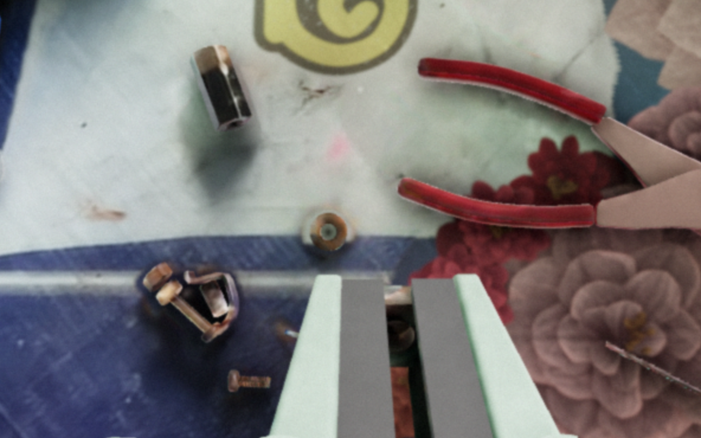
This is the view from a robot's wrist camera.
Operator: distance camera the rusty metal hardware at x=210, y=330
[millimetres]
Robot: Estimated at 304 mm.
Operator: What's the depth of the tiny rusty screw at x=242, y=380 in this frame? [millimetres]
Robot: It's 305 mm away.
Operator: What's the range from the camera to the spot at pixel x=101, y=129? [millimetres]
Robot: It's 328 mm away.
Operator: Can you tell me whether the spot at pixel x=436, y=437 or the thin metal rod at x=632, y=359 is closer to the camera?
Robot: Should be the spot at pixel x=436, y=437.
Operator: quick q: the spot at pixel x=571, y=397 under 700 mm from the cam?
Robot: Yes.
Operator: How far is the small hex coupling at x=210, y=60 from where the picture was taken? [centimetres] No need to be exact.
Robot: Maybe 31 cm.
